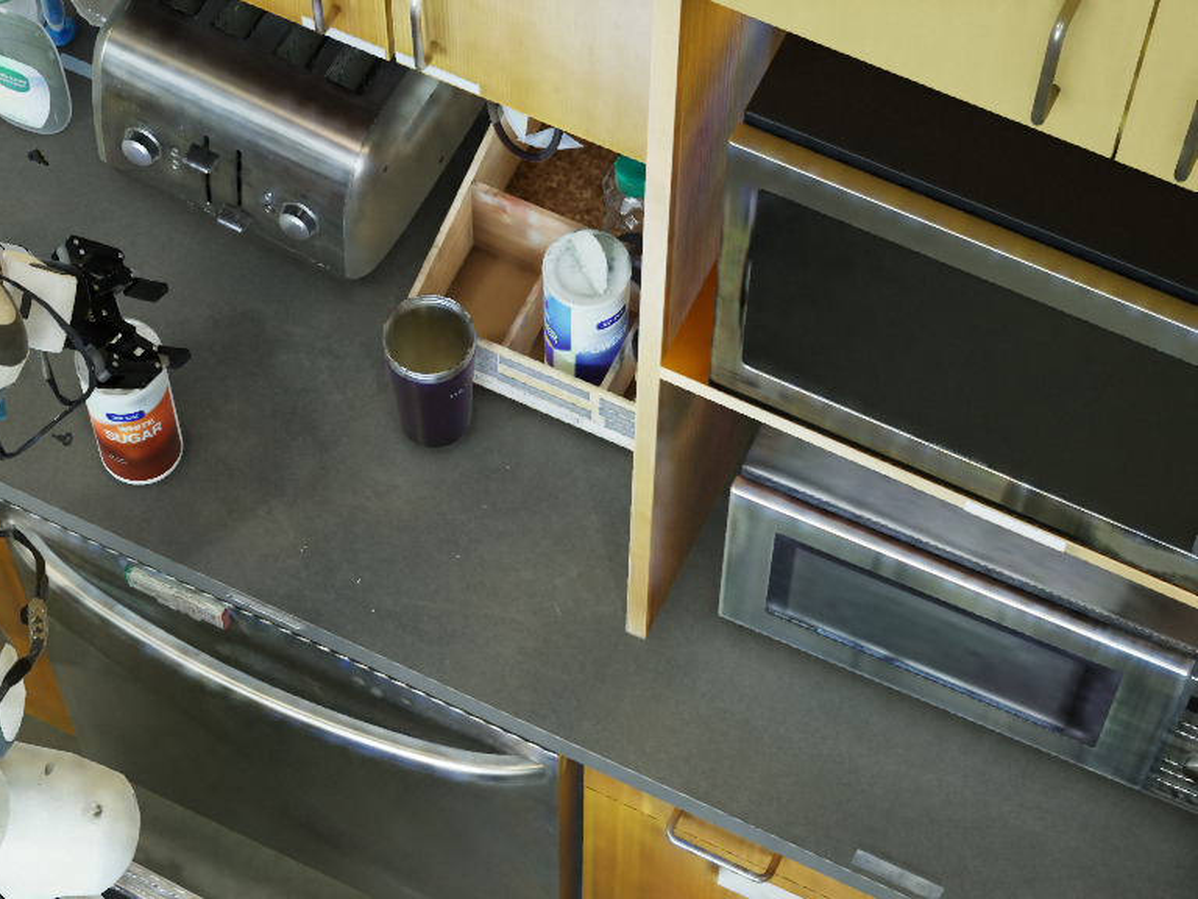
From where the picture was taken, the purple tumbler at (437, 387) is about 2.93 meters away.
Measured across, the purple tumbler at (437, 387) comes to 0.08 meters.
